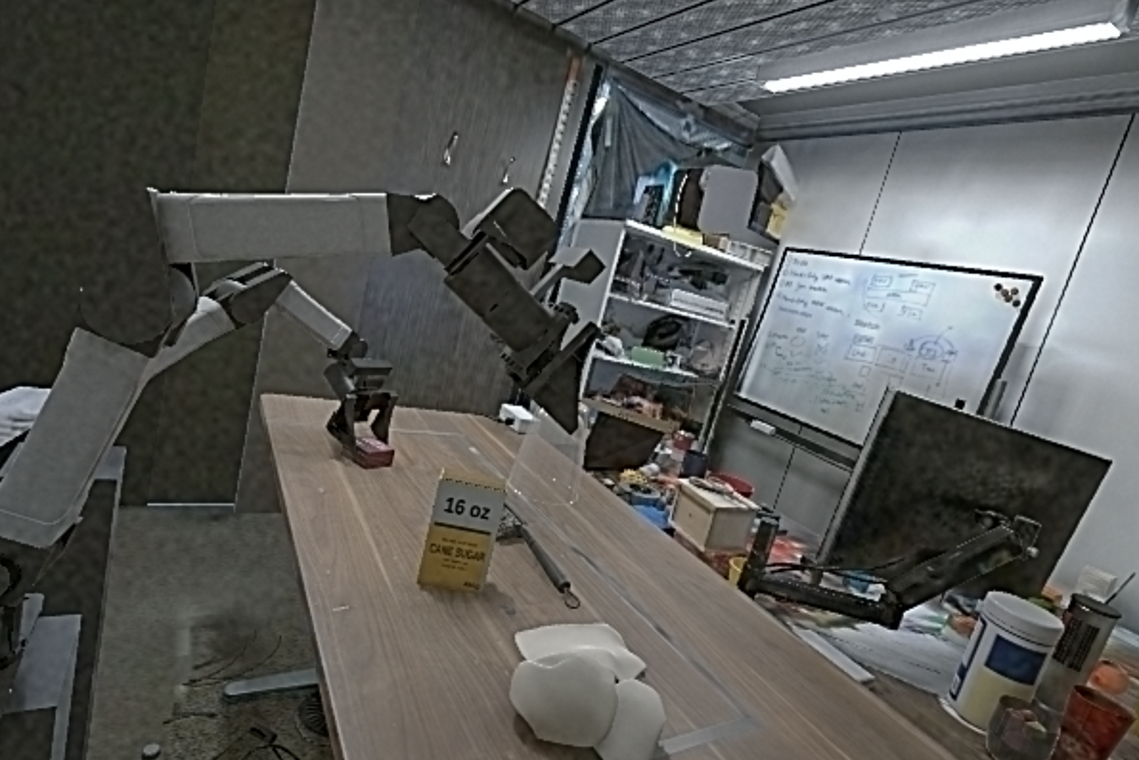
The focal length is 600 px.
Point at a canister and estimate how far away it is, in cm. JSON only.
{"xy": [1023, 632], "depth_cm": 97.8}
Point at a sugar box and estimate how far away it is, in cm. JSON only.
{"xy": [473, 540], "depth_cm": 86.7}
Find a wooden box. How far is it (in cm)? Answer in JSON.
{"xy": [711, 512], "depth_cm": 130.1}
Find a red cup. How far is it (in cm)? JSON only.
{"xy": [1088, 716], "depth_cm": 90.8}
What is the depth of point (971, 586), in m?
1.287
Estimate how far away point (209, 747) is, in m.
1.510
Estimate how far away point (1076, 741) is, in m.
0.917
